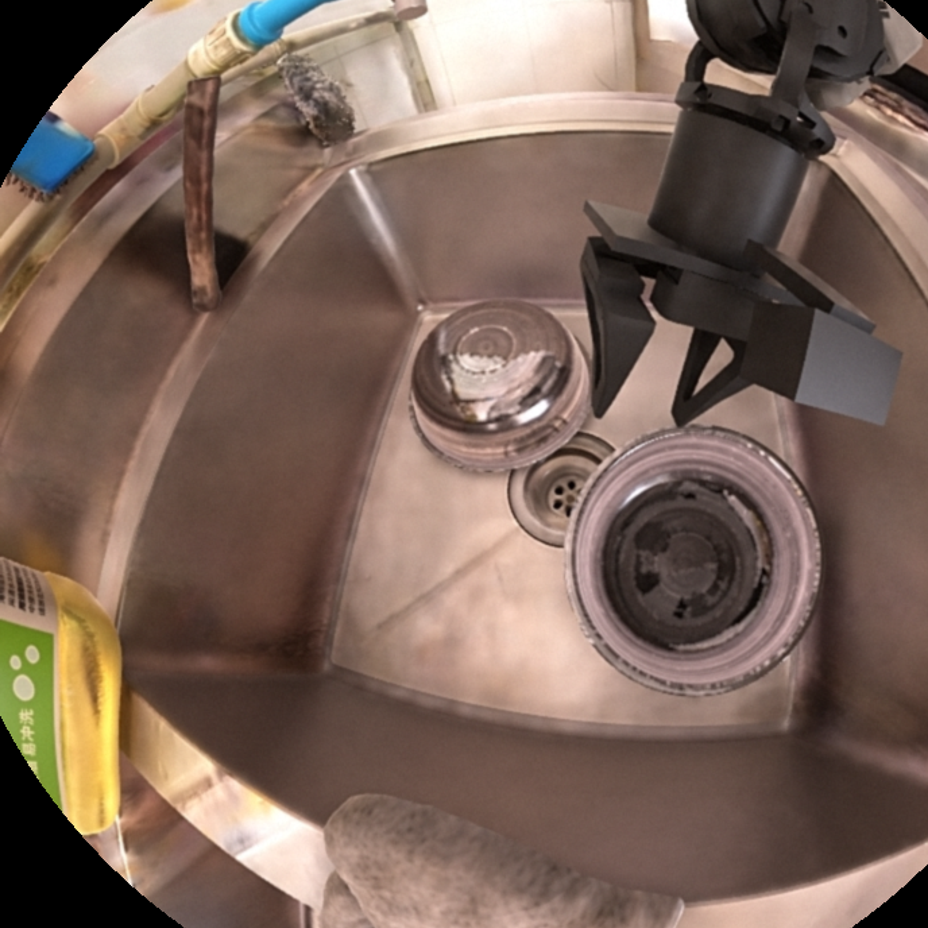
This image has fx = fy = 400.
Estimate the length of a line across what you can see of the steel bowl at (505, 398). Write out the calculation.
Real span: about 17.6 cm
Opposite edges: (500, 299), (500, 472)
Apparent span = 472 - 299 = 173 px
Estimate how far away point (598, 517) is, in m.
0.314
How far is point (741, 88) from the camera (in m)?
0.349
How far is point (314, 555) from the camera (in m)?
0.325
